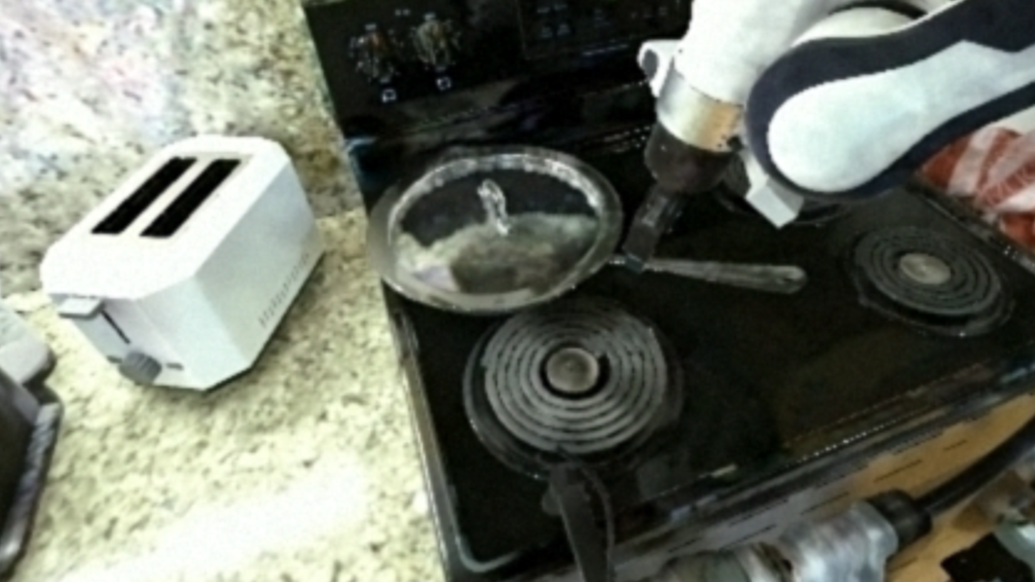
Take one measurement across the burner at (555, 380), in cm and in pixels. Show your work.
True span ≈ 18.5 cm
Edges: (489, 397), (661, 354)
Apparent span = √((661 − 489)² + (397 − 354)²) = 177 px
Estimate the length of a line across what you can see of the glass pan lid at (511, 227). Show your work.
True span ≈ 30.9 cm
Edges: (368, 227), (621, 227)
Apparent span = 621 − 368 = 253 px
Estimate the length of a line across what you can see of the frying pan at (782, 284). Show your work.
True span ≈ 14.9 cm
Edges: (654, 270), (805, 281)
Apparent span = √((805 − 654)² + (281 − 270)²) = 151 px
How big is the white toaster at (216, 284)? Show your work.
True span ≈ 24.9 cm
Edges: (127, 182), (268, 343)
Apparent span = √((268 − 127)² + (343 − 182)²) = 214 px
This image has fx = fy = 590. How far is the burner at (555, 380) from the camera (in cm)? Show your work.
Distance = focal length × true span / apparent span = 590 × 18.5 / 177 = 61.7 cm
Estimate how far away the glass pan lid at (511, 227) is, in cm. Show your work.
Distance = focal length × true span / apparent span = 590 × 30.9 / 253 = 72.1 cm
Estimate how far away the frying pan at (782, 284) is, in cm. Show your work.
Distance = focal length × true span / apparent span = 590 × 14.9 / 151 = 58.2 cm
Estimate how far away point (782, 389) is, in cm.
60.1
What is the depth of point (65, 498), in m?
0.61
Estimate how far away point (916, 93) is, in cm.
29.7
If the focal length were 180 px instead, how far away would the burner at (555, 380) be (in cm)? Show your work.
Distance = focal length × true span / apparent span = 180 × 18.5 / 177 = 18.8 cm
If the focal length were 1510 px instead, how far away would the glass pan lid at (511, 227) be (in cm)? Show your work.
Distance = focal length × true span / apparent span = 1510 × 30.9 / 253 = 184.4 cm
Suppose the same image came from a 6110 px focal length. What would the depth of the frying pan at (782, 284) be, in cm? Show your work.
Distance = focal length × true span / apparent span = 6110 × 14.9 / 151 = 602.9 cm
